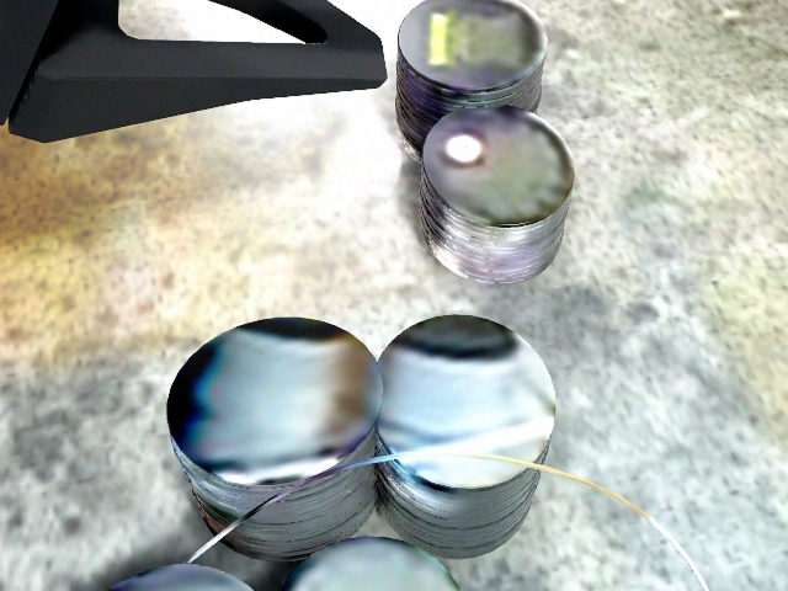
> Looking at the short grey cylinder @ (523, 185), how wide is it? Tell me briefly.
Somewhere near 3.8 centimeters.
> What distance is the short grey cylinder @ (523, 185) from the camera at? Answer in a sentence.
That's 24.9 centimeters.
